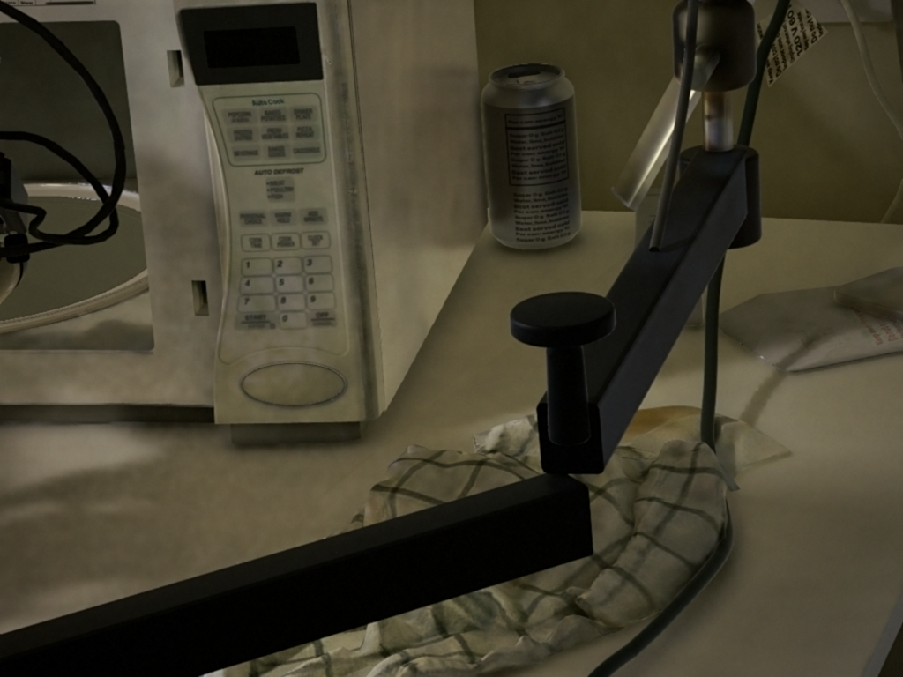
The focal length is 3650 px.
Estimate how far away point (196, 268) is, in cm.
228.5
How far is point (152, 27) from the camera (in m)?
2.232
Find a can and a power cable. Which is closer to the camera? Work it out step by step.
Can: at (514, 162), depth ≈ 257.0 cm
Power cable: at (640, 643), depth ≈ 194.3 cm
Compare the depths: 194.3 < 257.0
Answer: power cable
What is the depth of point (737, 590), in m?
2.035
